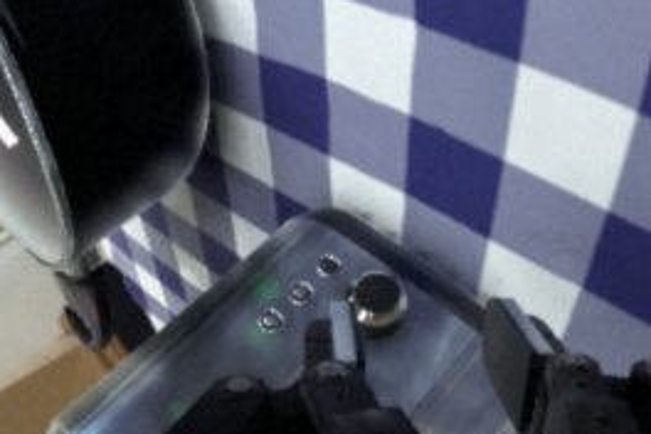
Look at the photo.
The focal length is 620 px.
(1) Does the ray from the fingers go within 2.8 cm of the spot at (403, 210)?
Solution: yes
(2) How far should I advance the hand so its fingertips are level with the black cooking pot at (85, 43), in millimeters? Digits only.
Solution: 96
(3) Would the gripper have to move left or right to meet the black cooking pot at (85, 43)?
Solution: left
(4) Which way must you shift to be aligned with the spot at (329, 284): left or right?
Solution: left
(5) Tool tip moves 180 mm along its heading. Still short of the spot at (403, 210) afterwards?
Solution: no
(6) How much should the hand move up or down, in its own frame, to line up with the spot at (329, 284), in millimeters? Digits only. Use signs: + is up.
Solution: -21
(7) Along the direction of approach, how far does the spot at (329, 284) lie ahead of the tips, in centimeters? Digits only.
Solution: 8.7
